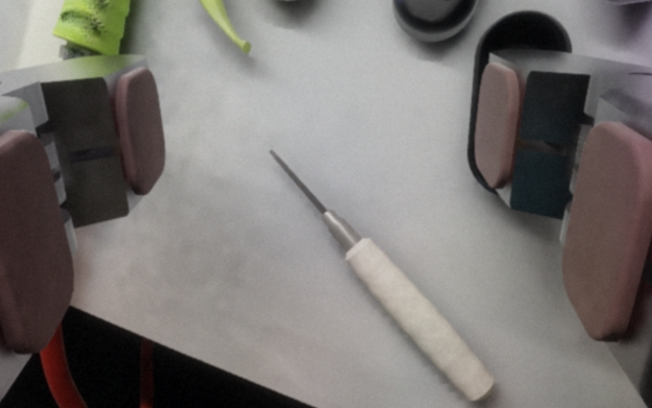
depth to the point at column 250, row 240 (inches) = 7.3
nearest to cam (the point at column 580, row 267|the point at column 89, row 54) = point at column 580, row 267
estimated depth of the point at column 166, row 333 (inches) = 7.6
